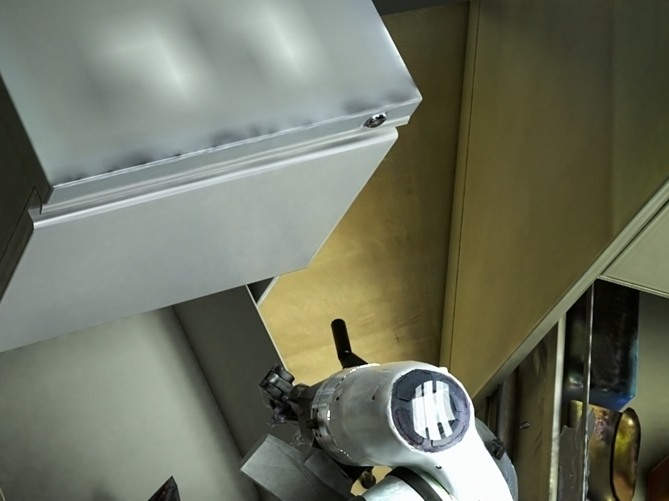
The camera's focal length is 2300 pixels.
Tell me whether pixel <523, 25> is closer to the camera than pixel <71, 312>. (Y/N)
N
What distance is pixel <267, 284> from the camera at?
I'd say 2.45 m.
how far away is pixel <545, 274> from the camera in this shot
Its depth is about 2.51 m.
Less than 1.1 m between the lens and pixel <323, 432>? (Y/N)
N
